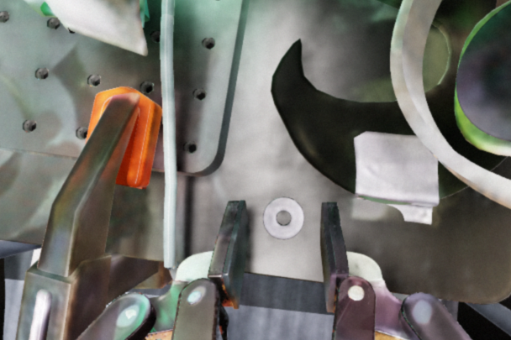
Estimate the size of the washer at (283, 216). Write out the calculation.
True size ≈ 2.0 cm
Edge pixels: (283, 196), (283, 239)
Size in the image = 239 - 196 = 43 px
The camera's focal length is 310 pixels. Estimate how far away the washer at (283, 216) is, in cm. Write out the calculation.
Distance from the camera = focal length · true size / size in the image = 310 · 2.0 / 43 = 14.4 cm
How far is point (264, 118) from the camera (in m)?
0.156
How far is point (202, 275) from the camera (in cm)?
10.6
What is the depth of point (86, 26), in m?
0.111
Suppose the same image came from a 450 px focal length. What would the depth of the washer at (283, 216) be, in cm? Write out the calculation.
Distance from the camera = focal length · true size / size in the image = 450 · 2.0 / 43 = 20.9 cm
